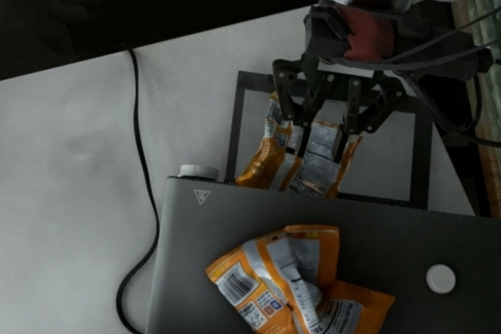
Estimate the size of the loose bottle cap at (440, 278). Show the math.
Physical size ≈ 2.8 cm
Edges: (440, 264), (440, 293)
Size in the image = 293 − 264 = 29 px
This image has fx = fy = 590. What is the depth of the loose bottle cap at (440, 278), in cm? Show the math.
Depth = focal length × physical size ÷ size in the image = 590 × 2.8 ÷ 29 = 57.0 cm
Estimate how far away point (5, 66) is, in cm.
158.2
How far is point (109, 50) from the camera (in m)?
1.641
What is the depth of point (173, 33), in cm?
168.7
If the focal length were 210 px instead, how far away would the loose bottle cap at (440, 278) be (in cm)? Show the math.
Depth = focal length × physical size ÷ size in the image = 210 × 2.8 ÷ 29 = 20.3 cm
